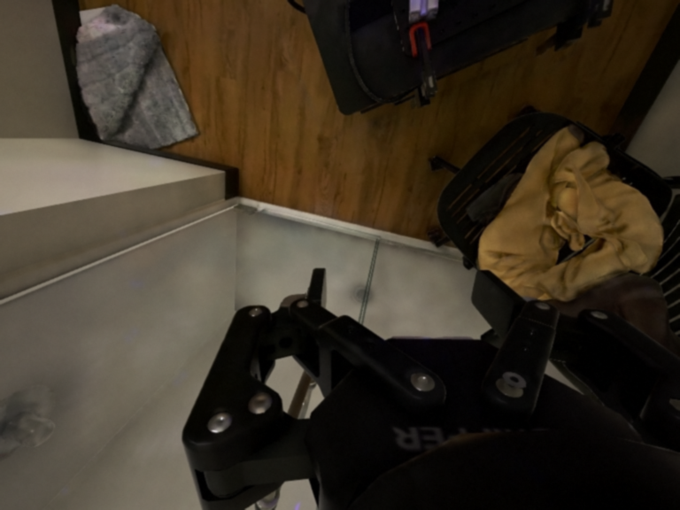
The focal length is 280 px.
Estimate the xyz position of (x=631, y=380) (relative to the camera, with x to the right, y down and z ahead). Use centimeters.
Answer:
(9.7, 4.2, 9.1)

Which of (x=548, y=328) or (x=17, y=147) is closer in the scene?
(x=548, y=328)

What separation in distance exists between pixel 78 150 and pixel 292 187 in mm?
910

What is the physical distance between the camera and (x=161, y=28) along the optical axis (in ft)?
4.014

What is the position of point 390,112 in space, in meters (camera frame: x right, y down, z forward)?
(0.217, -0.607, 1.175)

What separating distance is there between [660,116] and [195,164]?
1.768 metres

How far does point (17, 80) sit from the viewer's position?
3.678 ft

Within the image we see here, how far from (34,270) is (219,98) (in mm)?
1013

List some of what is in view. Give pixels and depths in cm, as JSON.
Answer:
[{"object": "black office chair", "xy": [645, 173], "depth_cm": 67.3}, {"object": "yellow cloth", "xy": [531, 226], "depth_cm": 74.5}, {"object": "bath mat", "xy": [136, 85], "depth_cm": 132.4}]

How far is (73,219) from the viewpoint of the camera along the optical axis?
705 mm

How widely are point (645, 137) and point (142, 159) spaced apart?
6.273 ft

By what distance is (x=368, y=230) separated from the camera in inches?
54.47

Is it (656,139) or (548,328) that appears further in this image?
(656,139)

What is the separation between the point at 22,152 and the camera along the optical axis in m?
0.993

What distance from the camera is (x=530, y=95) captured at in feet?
3.478

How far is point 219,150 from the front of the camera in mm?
1386

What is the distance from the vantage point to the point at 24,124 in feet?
3.856

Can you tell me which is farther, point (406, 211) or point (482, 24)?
point (406, 211)
